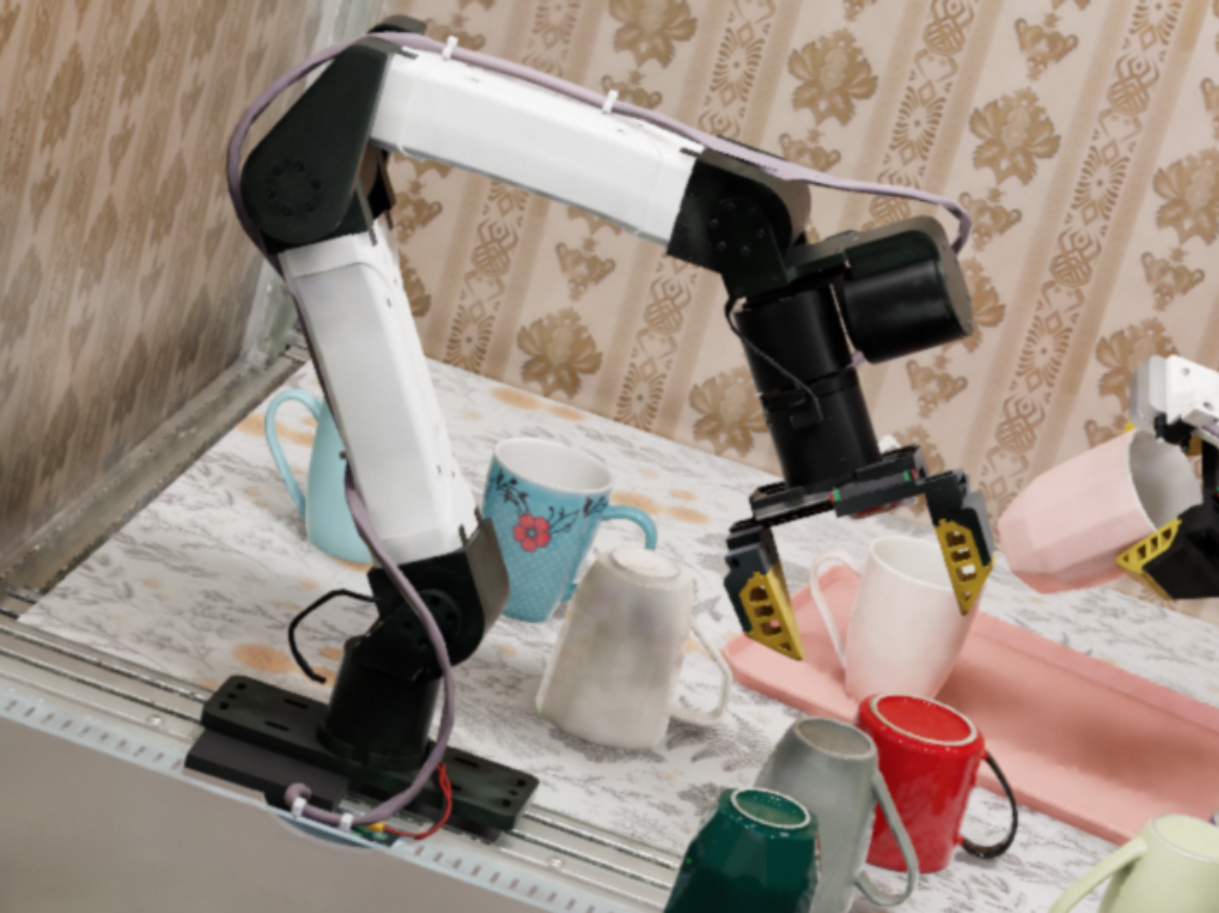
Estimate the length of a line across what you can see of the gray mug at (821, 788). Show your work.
Actual size ≈ 10.9 cm
Endpoints: (796, 720), (858, 888)
Size in pixels = √((858 - 796)² + (888 - 720)²) = 179 px
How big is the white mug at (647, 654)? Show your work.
Actual size ≈ 12.2 cm
Endpoints: (616, 749), (678, 564)
Size in pixels = √((678 - 616)² + (749 - 564)²) = 195 px
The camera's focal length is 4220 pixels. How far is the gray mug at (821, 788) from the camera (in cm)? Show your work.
Depth = focal length × actual size / size in pixels = 4220 × 10.9 / 179 = 257.0 cm
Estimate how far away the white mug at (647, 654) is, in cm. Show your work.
Depth = focal length × actual size / size in pixels = 4220 × 12.2 / 195 = 264.0 cm
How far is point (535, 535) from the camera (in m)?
2.762
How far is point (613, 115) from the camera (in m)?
2.350
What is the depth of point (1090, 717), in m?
2.903
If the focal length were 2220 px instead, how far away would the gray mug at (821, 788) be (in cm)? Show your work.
Depth = focal length × actual size / size in pixels = 2220 × 10.9 / 179 = 135.2 cm
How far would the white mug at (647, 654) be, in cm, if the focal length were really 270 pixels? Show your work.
Depth = focal length × actual size / size in pixels = 270 × 12.2 / 195 = 16.9 cm
